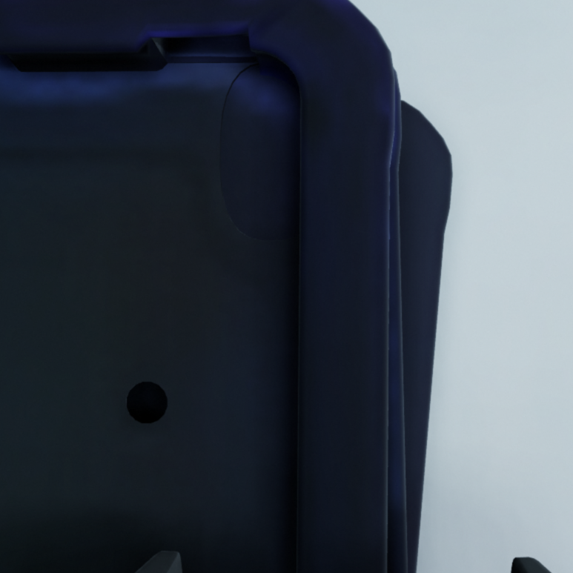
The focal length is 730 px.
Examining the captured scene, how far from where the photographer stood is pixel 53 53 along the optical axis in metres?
0.121

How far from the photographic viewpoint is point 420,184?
0.164 meters

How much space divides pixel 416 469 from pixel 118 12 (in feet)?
0.362

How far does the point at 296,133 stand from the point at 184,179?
0.070ft

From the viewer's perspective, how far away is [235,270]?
12.7 centimetres

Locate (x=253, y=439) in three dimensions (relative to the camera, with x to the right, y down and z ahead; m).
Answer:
(-0.006, 0.026, 0.125)

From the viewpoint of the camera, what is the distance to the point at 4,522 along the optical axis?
12.8cm

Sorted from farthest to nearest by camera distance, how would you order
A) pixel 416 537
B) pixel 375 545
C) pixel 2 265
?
pixel 416 537
pixel 2 265
pixel 375 545

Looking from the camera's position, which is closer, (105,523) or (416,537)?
(105,523)

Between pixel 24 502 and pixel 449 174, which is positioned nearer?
pixel 24 502

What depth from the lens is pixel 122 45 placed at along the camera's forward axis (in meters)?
0.118

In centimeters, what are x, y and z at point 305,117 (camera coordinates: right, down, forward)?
(0.3, -2.6, 11.4)

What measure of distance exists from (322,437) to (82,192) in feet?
0.199

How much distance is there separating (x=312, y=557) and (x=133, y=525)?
0.113 feet

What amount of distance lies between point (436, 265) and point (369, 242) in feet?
0.184

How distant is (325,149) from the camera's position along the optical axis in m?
0.114

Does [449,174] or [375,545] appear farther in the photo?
[449,174]

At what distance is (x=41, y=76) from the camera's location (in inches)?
5.21

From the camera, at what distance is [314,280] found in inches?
4.44

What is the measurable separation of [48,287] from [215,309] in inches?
1.17

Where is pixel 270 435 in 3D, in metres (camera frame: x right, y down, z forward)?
(-0.003, 0.026, 0.125)

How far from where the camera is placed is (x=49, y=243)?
13.1cm

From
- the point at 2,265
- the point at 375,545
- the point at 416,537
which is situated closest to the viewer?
the point at 375,545
